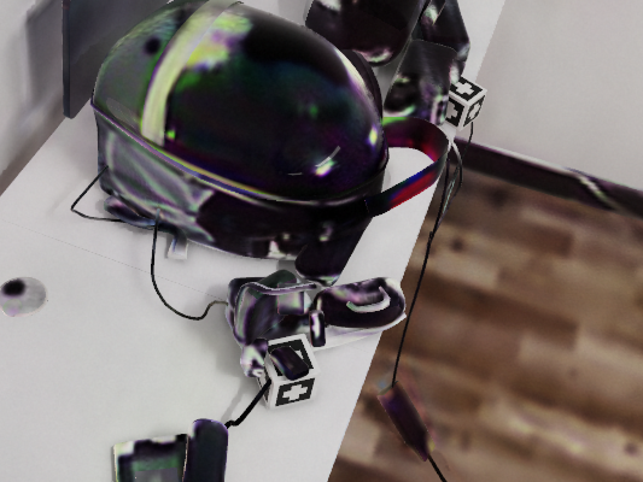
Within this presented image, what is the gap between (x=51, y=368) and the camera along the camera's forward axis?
4.262 feet

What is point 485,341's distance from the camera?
240.8cm

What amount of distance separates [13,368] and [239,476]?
1.086 ft

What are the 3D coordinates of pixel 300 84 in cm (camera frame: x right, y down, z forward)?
(-2.9, -21.9, 138.8)

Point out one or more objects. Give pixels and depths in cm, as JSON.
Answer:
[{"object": "glossy black dome", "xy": [226, 134], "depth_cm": 134.8}]

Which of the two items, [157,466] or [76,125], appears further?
[76,125]

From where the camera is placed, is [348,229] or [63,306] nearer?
[63,306]

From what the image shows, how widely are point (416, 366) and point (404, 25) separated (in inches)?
34.58

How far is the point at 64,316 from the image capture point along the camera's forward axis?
1.358 meters

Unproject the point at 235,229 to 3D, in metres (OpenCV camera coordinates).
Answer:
(-0.123, -0.016, 1.420)

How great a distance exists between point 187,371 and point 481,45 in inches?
37.65

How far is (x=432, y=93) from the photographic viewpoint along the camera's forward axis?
168.9 cm

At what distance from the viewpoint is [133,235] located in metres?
1.474

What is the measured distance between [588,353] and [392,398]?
57.7 cm

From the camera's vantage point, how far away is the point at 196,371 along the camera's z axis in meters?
1.329

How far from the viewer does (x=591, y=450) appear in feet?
7.362

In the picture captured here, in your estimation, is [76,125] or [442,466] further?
[442,466]

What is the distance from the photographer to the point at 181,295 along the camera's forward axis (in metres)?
1.412
